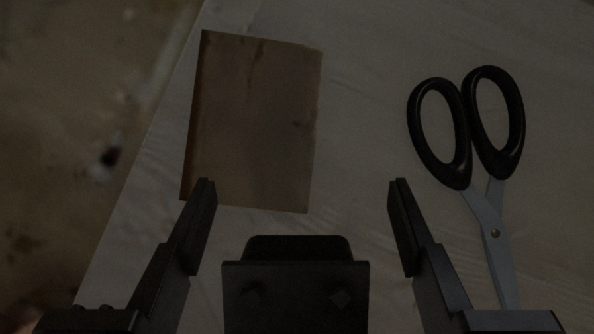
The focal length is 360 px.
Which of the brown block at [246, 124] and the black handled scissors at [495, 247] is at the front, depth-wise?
the brown block
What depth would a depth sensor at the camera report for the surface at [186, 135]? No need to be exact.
about 9 inches
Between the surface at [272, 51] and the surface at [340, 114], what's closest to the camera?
the surface at [272, 51]
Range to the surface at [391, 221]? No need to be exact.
about 6 inches
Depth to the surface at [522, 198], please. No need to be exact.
about 9 inches
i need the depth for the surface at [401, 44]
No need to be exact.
about 9 inches
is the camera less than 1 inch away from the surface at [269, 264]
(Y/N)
N
